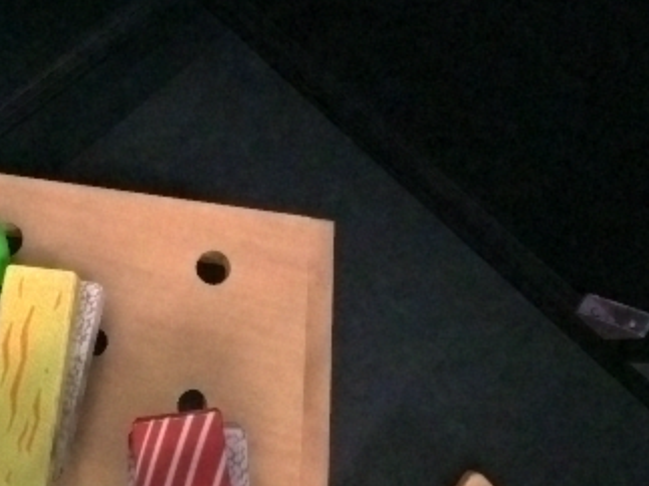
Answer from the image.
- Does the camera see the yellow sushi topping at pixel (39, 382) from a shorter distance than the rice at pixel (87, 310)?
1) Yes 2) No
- 1
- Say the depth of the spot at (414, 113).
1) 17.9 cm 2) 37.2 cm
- 2
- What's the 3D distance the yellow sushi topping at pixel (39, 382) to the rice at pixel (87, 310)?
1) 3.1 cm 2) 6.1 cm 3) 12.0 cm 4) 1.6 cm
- 1
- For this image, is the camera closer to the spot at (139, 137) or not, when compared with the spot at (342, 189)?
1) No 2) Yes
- 2
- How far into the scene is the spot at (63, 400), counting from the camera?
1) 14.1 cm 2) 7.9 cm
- 1
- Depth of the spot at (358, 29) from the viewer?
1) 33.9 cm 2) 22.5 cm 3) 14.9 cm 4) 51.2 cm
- 1
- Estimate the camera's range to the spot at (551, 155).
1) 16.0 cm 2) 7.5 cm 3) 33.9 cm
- 3
